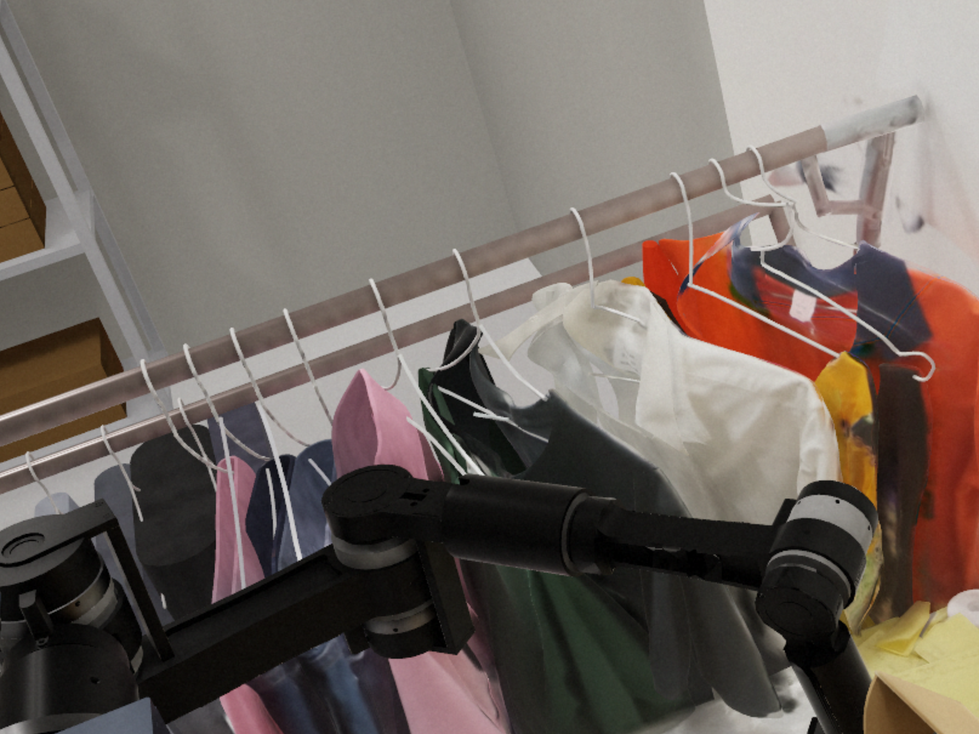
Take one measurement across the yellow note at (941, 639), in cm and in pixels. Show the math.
Physical span ~ 6.8 cm
Edge pixels: (914, 649), (975, 627)
Span in pixels = sqrt((975 - 914)**2 + (649 - 627)**2) = 65 px
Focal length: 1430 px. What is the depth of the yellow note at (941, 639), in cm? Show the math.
Depth = focal length * physical span / span in pixels = 1430 * 6.8 / 65 = 149.6 cm
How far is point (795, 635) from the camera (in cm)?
97.4
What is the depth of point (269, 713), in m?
1.300
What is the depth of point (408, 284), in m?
1.345
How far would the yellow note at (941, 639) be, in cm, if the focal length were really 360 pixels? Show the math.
Depth = focal length * physical span / span in pixels = 360 * 6.8 / 65 = 37.7 cm
